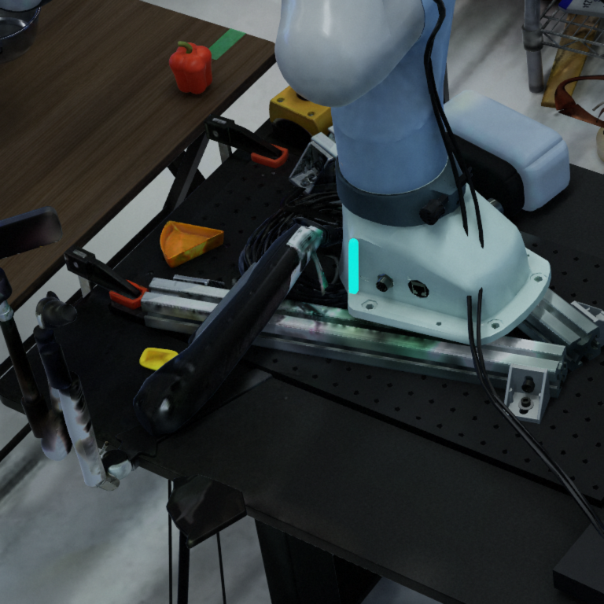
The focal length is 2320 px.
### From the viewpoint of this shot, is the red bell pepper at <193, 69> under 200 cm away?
no

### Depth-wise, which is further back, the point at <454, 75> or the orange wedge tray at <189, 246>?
The point at <454, 75> is further away.

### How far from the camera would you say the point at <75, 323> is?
Depth: 253 cm.

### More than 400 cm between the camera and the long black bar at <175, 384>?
no

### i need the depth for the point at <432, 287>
Estimated at 233 cm.

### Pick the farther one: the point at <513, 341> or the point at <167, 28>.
I'd go with the point at <167, 28>.

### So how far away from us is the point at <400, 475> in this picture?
Its depth is about 230 cm.

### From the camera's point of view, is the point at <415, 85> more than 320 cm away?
no

